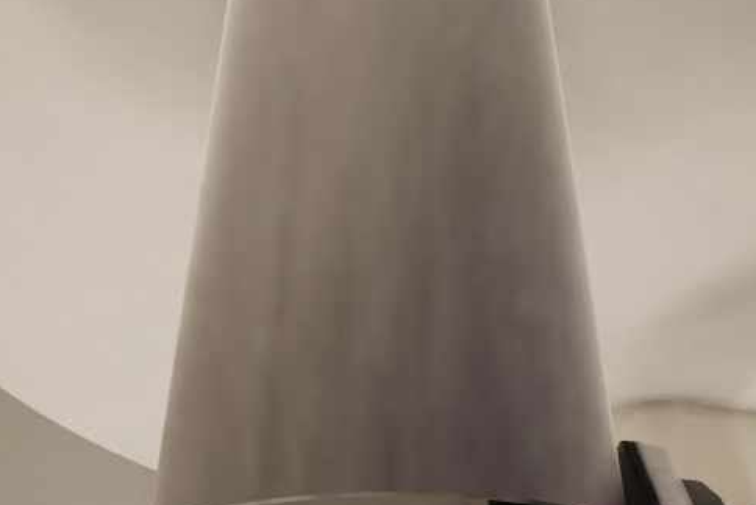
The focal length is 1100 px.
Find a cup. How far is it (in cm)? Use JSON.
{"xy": [395, 357], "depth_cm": 13.1}
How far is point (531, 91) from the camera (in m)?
0.160
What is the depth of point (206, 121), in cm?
25.7
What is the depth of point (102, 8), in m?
0.220
